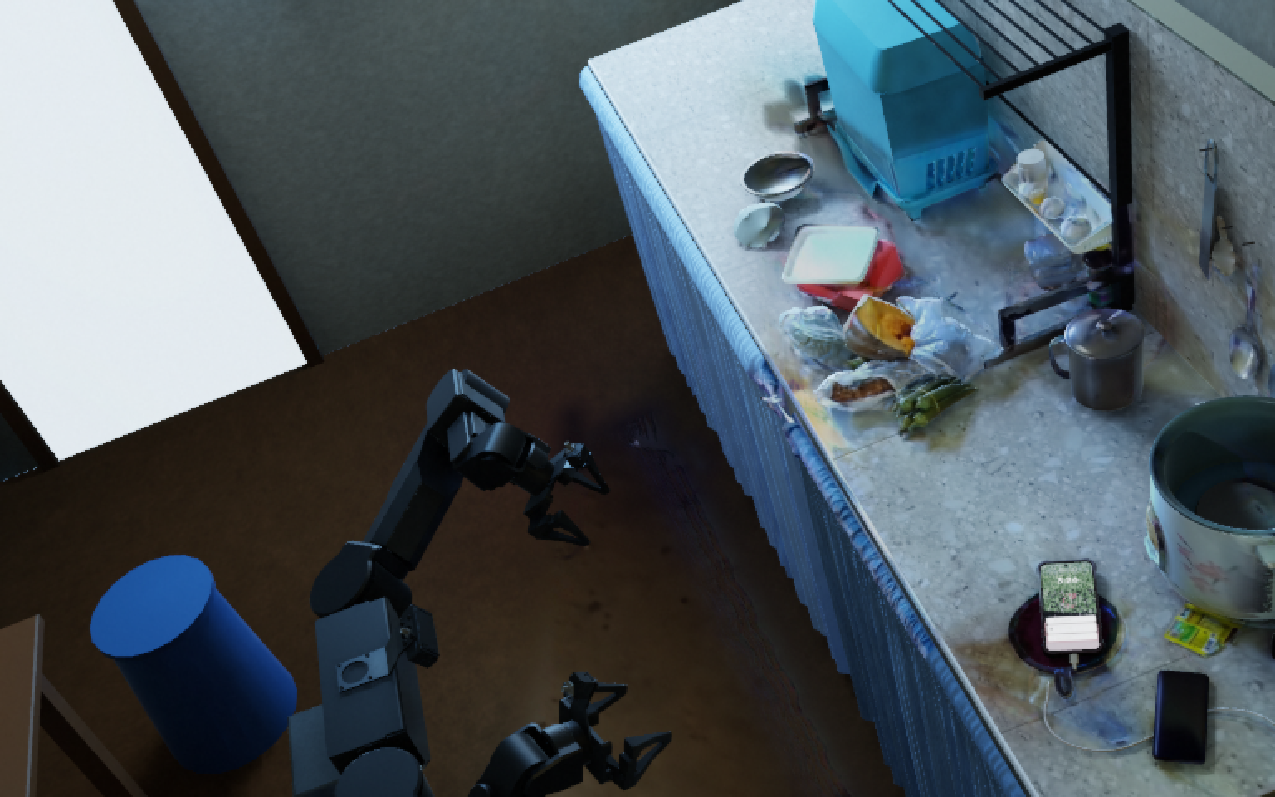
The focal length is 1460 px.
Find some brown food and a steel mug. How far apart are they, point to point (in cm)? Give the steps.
Brown food: at (845, 396), depth ≈ 248.7 cm
Steel mug: at (1098, 394), depth ≈ 234.6 cm
Offset in the image plane ≈ 38.5 cm
Depth offset = 248.7 − 234.6 = 14.1 cm
Straight-line distance = √(offset in the image plane² + depth offset²) = √(38.5² + 14.1²) = 41.0 cm
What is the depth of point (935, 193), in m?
2.827
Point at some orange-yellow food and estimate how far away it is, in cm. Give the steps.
Pixel: (885, 321)
Opposite edges: (850, 317), (913, 351)
Size in pixels = √((913 − 850)² + (351 − 317)²) = 72 px
Actual size ≈ 12.3 cm
Depth = focal length × actual size / size in pixels = 1460 × 12.3 / 72 = 249.4 cm
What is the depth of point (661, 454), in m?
3.970
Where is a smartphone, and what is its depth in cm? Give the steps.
Pixel: (1056, 578)
Opposite edges: (1041, 610), (1098, 607)
Size in pixels = √((1098 − 1041)² + (610 − 607)²) = 57 px
Actual size ≈ 8.0 cm
Depth = focal length × actual size / size in pixels = 1460 × 8.0 / 57 = 204.9 cm
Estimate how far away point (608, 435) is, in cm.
408.0
